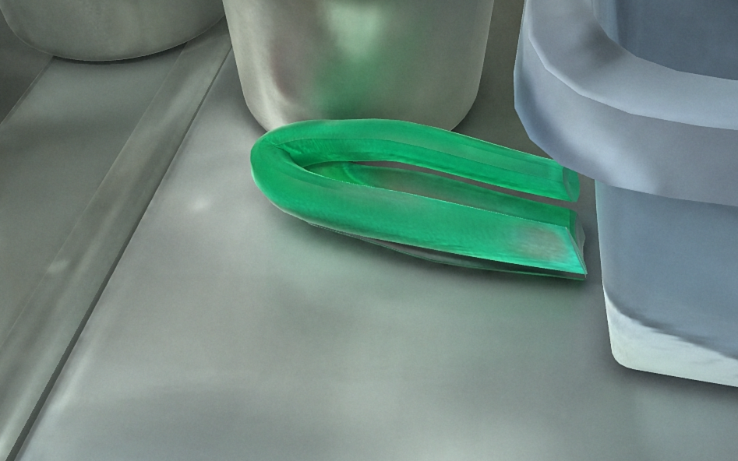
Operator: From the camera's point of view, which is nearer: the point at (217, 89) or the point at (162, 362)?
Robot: The point at (162, 362)
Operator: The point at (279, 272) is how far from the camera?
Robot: 15.3 inches
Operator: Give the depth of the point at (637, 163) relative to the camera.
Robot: 7.7 inches
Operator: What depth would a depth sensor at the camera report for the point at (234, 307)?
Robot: 14.8 inches
